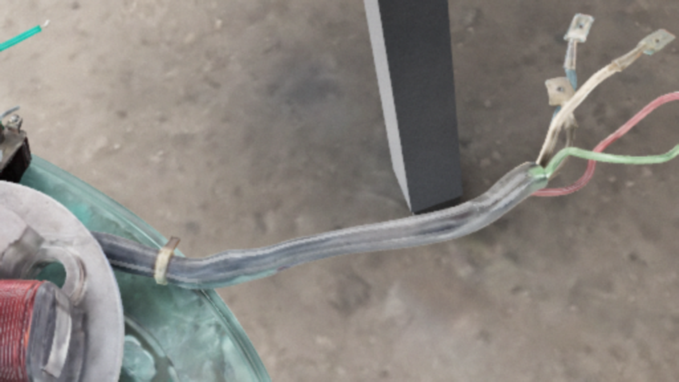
**Question:** How far off is the sleeved wiring harness @ column 371, row 239 from whoever took this picture?
Options: 440 mm | 886 mm
**Answer:** 440 mm

**Question:** distance camera the point at column 663, row 1
Options: 700 mm | 1032 mm
**Answer:** 1032 mm

**Question:** 450 mm: is the point at column 232, row 43 farther than that from the camera?
Options: Yes | No
**Answer:** Yes

**Question:** How far into the scene is the point at column 366, row 33, counting from the camera?
Options: 1053 mm | 1630 mm
**Answer:** 1053 mm

**Question:** distance camera the point at column 365, row 344
Options: 1719 mm | 920 mm | 493 mm | 264 mm
**Answer:** 920 mm

**Question:** Estimate the distance that separates the sleeved wiring harness @ column 371, row 239 and the point at column 32, row 49.
Options: 415 mm | 1255 mm | 722 mm
**Answer:** 722 mm

**Question:** Depth of the point at column 322, row 203 from the viewer?
Options: 981 mm | 484 mm | 689 mm | 340 mm
**Answer:** 981 mm

